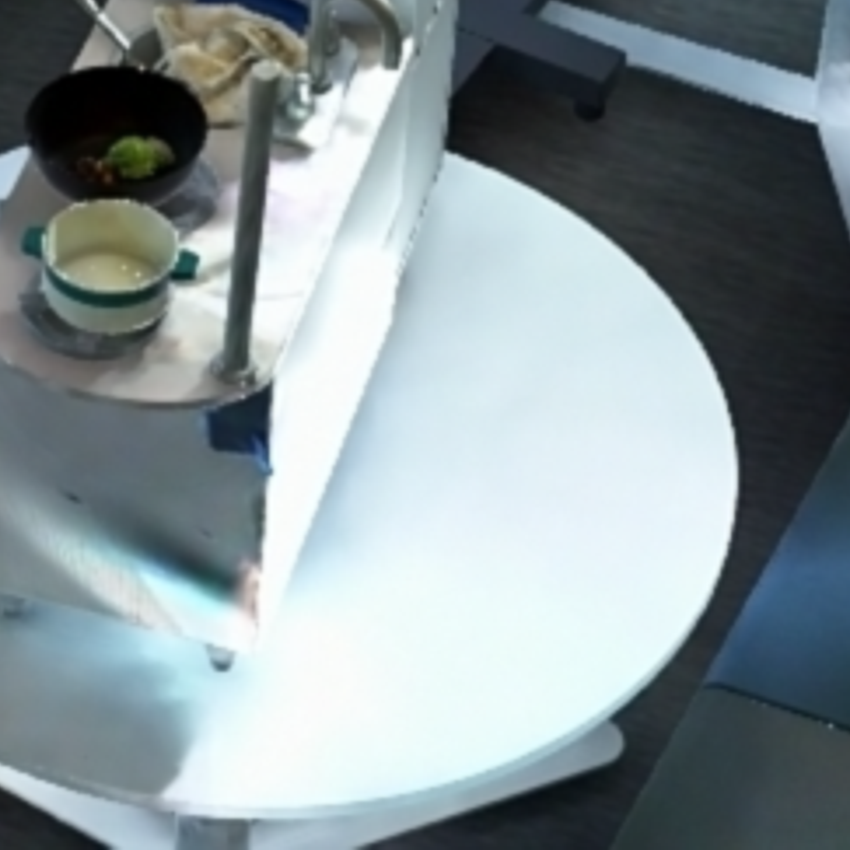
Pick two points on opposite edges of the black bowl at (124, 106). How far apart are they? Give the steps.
Physical size ≈ 16.5 cm
Endpoints: (28, 136), (205, 136)
Apparent size = 205 - 28 = 177 px
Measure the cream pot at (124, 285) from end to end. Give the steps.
Physical size ≈ 13.2 cm
Endpoints: (45, 298), (174, 233)
Apparent size = sqrt((174 - 45)^2 + (298 - 233)^2) = 144 px
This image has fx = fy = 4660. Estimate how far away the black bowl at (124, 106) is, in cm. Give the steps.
Depth = focal length * physical size / apparent size = 4660 * 16.5 / 177 = 434.4 cm
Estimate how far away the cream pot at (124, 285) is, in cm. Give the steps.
Depth = focal length * physical size / apparent size = 4660 * 13.2 / 144 = 427.2 cm
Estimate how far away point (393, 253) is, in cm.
474.7
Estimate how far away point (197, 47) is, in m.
4.492
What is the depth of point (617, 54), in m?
6.299
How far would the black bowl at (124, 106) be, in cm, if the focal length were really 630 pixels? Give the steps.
Depth = focal length * physical size / apparent size = 630 * 16.5 / 177 = 58.7 cm
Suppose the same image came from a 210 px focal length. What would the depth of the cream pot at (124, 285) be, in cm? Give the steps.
Depth = focal length * physical size / apparent size = 210 * 13.2 / 144 = 19.2 cm
